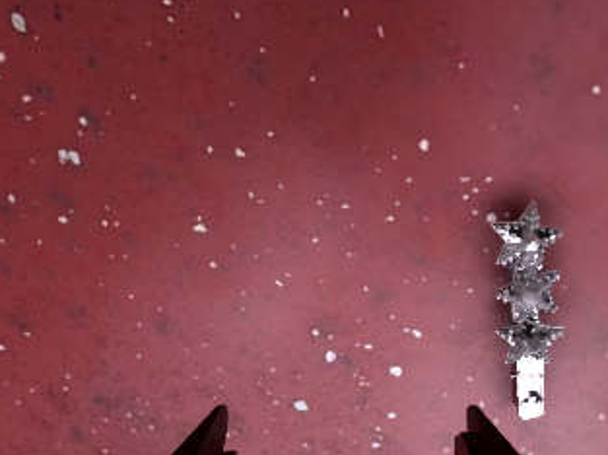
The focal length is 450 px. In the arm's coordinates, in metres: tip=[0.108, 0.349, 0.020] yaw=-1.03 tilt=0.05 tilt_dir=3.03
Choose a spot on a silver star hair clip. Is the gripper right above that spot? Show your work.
Silver star hair clip: pixel (523, 298)
Spot straight below the gripper: (354, 289)
Offset right in the image ≈ 0.044 m
Offset up in the image ≈ 0.004 m
Image right, in the arm's axes = (cos(yaw), sin(yaw)) = (cos(-1.03), sin(-1.03)) = (0.515, -0.857)
Image up, in the arm's axes = (-sin(yaw), cos(yaw)) = (0.857, 0.515)
Move = offset right × image right + offset up × image up = 0.044 × (0.515, -0.857) + 0.004 × (0.857, 0.515) = (0.026, -0.036) m
Target = tip + move = (0.108, 0.349) + (0.026, -0.036) = (0.134, 0.313) m
Distance to move = √(0.026² + (-0.036)²) = 0.044 m
Lined up (within 0.02 m)? 0.044 ≥ 0.02, so no
